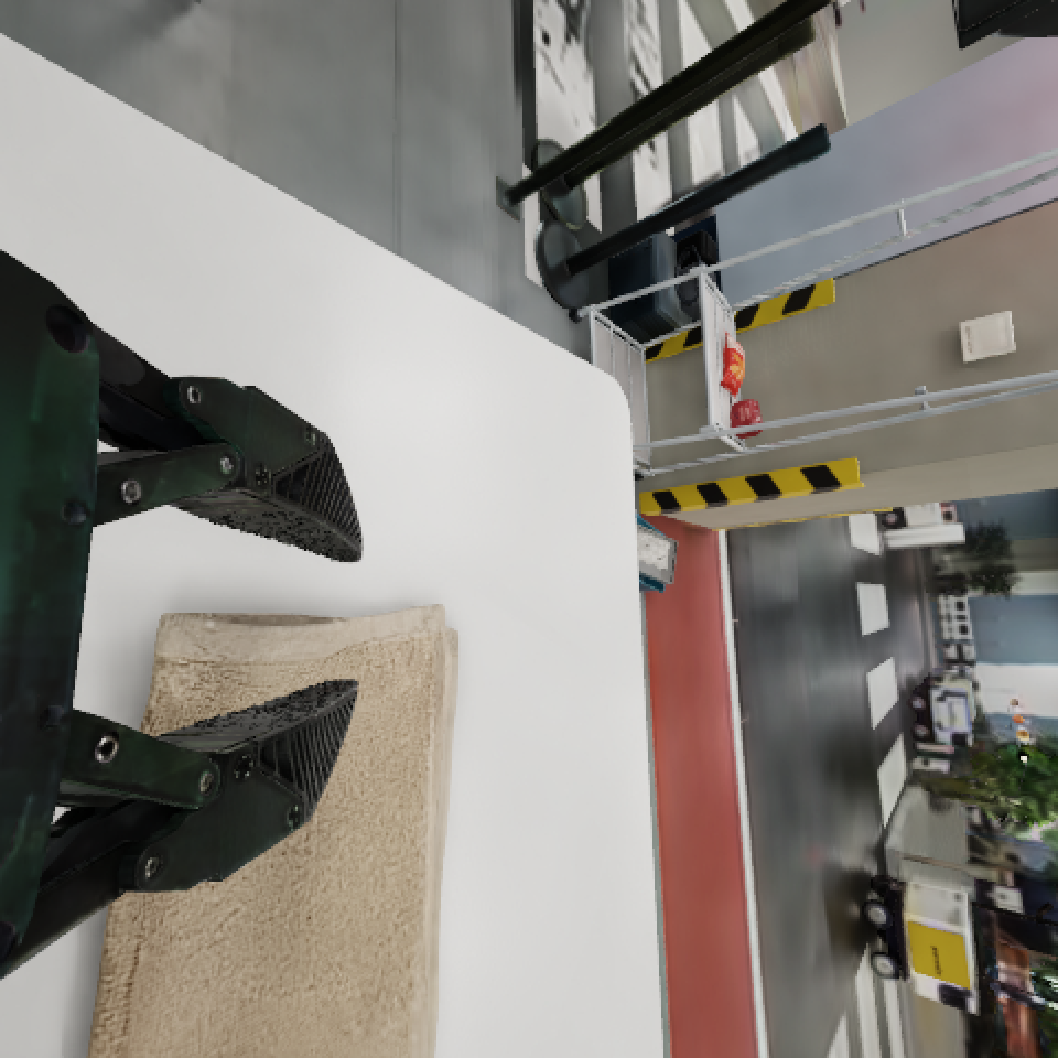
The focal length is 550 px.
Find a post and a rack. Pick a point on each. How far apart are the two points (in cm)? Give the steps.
Post: pixel (558, 274), depth ≈ 191.5 cm
Rack: pixel (715, 314), depth ≈ 182.6 cm
Offset across the image ≈ 54.4 cm
Depth offset = 191.5 - 182.6 = 8.9 cm
Distance = √(offset across the image² + depth offset²) = √(54.4² + 8.9²) = 55.1 cm
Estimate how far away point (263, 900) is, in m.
0.250
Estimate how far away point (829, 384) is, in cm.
184.8
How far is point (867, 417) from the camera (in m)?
1.768
